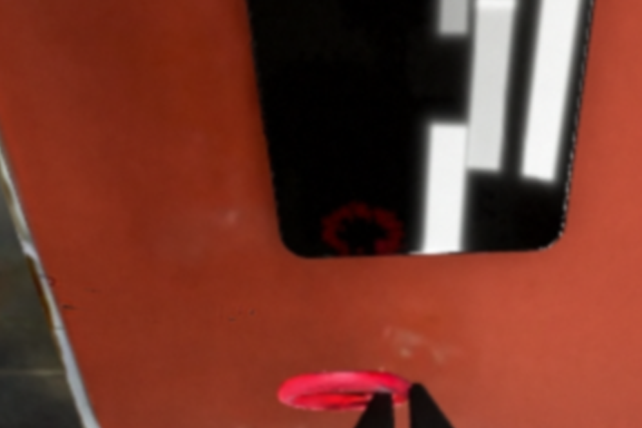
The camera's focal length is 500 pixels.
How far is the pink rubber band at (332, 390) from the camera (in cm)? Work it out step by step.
Real size ~ 2.6 cm
Opposite edges: (279, 390), (407, 390)
Size in the image = 407 - 279 = 128 px
Depth = focal length * real size / size in the image = 500 * 2.6 / 128 = 10.2 cm
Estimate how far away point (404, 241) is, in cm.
13.7
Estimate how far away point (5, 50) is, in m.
0.123
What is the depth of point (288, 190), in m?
0.130
